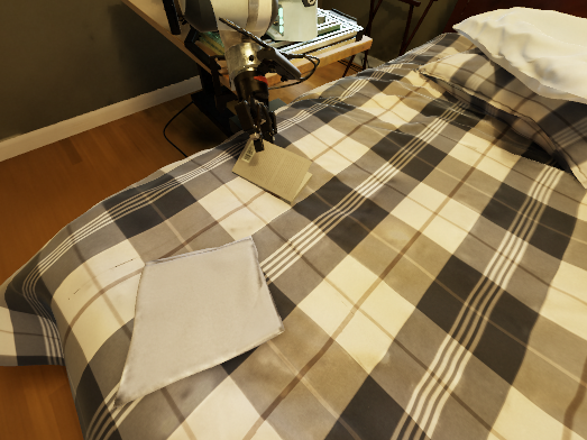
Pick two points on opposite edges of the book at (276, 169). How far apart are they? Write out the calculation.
Real size ≈ 17.9 cm
Endpoints: (242, 151), (306, 186)
Size in pixels = sqrt((306 - 242)^2 + (186 - 151)^2) = 73 px
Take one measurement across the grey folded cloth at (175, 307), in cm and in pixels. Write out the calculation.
Real size ≈ 20.2 cm
Endpoints: (155, 260), (202, 370)
Size in pixels = sqrt((202 - 155)^2 + (370 - 260)^2) = 120 px
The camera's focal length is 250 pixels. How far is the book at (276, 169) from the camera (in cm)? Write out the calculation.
Depth = focal length * real size / size in pixels = 250 * 17.9 / 73 = 61.3 cm
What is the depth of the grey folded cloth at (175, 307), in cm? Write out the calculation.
Depth = focal length * real size / size in pixels = 250 * 20.2 / 120 = 42.1 cm
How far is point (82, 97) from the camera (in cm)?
155.1
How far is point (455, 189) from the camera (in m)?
0.643
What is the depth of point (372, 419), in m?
0.354
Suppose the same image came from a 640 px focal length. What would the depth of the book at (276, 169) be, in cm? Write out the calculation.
Depth = focal length * real size / size in pixels = 640 * 17.9 / 73 = 156.9 cm
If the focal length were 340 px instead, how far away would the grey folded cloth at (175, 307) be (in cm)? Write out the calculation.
Depth = focal length * real size / size in pixels = 340 * 20.2 / 120 = 57.2 cm
